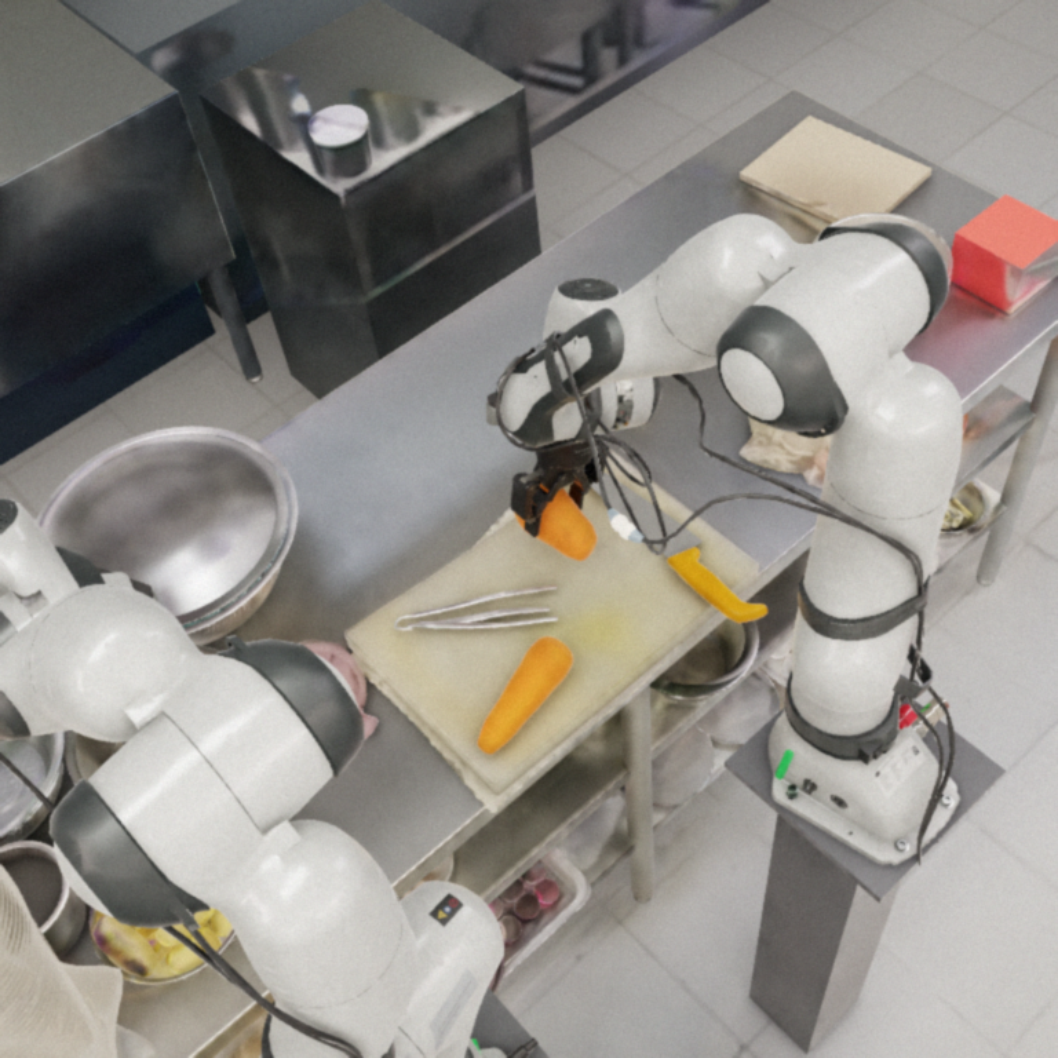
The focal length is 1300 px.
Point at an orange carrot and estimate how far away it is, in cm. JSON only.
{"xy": [553, 663], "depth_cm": 157.4}
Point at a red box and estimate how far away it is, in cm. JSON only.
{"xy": [1020, 236], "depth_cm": 195.6}
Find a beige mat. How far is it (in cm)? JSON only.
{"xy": [459, 765], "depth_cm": 159.6}
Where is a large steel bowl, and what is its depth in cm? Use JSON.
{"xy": [219, 620], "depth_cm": 162.0}
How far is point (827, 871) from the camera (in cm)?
164.9
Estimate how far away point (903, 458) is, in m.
1.061
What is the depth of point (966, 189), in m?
2.168
